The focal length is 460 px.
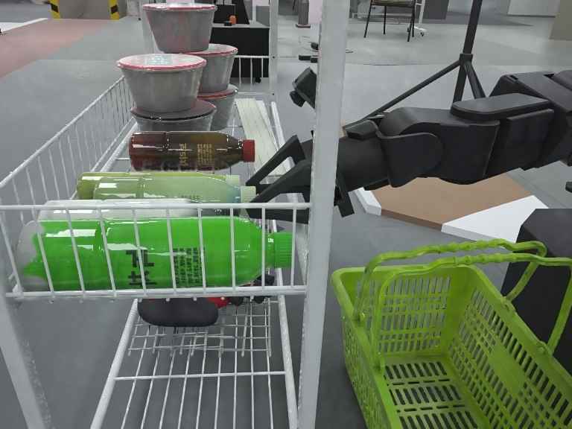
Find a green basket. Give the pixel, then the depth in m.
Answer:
(369, 383), 0.639 m

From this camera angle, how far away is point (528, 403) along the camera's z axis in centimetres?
62.7

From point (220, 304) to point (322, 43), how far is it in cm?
55.1

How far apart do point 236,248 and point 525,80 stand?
0.430m

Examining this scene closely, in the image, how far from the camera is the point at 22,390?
39.7 cm

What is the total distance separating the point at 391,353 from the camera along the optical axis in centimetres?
83.0

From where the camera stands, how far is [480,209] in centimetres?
134.8

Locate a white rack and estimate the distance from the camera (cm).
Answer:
(328, 69), 29.1 cm

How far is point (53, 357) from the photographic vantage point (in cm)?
81.6

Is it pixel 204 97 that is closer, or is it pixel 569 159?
pixel 569 159

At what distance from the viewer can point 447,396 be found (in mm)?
761

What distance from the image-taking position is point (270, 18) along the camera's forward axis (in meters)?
0.910

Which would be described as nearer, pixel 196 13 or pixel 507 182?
pixel 196 13

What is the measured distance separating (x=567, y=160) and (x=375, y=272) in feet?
1.049

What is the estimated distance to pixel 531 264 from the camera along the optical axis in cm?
63.5

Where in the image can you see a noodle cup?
[151,85]

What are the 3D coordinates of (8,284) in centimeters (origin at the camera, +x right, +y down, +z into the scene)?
(-21.6, 5.5, 35.9)

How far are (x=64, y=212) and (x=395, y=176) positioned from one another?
0.313 metres

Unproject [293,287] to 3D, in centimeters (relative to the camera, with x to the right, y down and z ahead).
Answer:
(0.6, 5.9, 37.3)

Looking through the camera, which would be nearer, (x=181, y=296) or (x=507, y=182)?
(x=181, y=296)
